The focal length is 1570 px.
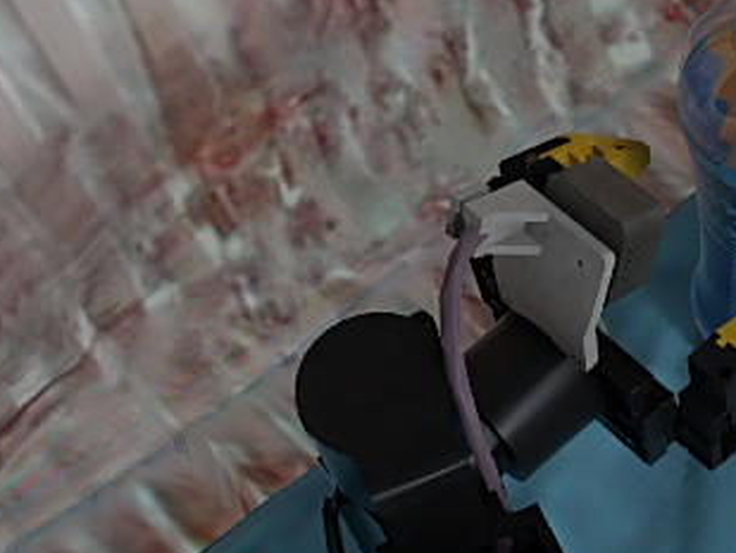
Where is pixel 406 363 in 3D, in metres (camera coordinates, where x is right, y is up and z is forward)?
(0.013, -0.031, 0.550)

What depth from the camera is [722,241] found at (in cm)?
66.9

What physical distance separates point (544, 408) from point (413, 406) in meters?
0.093

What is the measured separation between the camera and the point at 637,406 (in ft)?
2.007

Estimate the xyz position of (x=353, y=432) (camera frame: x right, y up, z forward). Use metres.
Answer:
(-0.005, -0.054, 0.541)

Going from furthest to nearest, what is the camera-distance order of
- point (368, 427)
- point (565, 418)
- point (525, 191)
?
point (565, 418), point (525, 191), point (368, 427)

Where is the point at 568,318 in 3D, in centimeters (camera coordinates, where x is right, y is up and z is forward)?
(7.6, -1.6, 59.0)

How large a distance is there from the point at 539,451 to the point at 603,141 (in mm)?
149

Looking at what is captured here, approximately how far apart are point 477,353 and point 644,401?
0.069 meters

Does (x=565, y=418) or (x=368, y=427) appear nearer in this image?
(x=368, y=427)

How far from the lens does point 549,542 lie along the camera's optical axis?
1.945 ft

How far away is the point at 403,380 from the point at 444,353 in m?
0.017

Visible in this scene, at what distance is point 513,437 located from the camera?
24.17 inches

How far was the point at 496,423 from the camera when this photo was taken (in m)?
0.612

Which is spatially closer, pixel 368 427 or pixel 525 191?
pixel 368 427

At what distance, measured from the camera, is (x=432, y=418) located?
53.8 centimetres

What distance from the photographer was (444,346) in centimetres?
54.5

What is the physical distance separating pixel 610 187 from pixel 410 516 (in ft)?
0.464

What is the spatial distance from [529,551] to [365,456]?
0.093 meters

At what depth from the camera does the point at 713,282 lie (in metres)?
0.705

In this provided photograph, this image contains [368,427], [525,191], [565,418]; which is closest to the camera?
[368,427]

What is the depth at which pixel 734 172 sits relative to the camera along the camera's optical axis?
60.6cm
